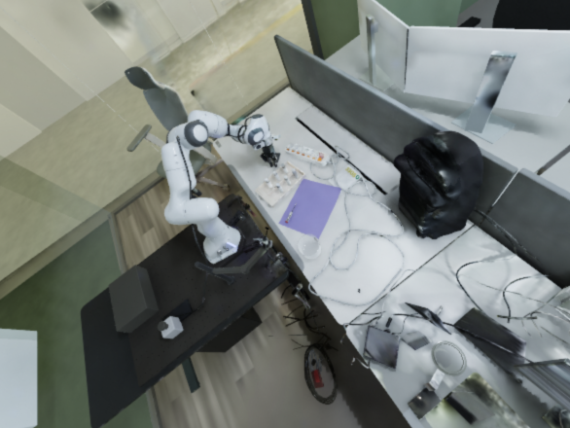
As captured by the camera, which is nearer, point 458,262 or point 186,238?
point 458,262

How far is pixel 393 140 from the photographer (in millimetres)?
1277

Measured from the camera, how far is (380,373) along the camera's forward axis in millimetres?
1013

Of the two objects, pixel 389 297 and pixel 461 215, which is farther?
pixel 389 297

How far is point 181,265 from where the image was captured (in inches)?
59.83

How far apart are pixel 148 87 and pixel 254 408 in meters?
2.550

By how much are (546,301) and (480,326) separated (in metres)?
0.262

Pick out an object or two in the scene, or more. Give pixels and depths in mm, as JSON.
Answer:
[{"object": "chair", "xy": [164, 103], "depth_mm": 2288}, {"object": "black backpack", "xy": [436, 171], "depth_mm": 884}, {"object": "drink cup", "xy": [453, 367], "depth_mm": 845}, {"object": "purple paper", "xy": [320, 199], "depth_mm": 1459}]

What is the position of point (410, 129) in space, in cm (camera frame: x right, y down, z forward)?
(54.3, -36.5, 110.9)

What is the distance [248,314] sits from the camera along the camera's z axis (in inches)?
72.02

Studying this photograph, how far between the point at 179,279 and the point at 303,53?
1.473 metres

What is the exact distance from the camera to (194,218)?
3.651ft

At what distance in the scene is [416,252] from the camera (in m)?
1.170

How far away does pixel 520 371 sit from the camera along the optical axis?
31.50 inches

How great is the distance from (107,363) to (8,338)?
0.585m

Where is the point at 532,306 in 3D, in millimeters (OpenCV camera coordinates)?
(920, 345, 953)

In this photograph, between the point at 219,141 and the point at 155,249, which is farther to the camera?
the point at 155,249

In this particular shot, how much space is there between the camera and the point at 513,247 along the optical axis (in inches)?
41.60
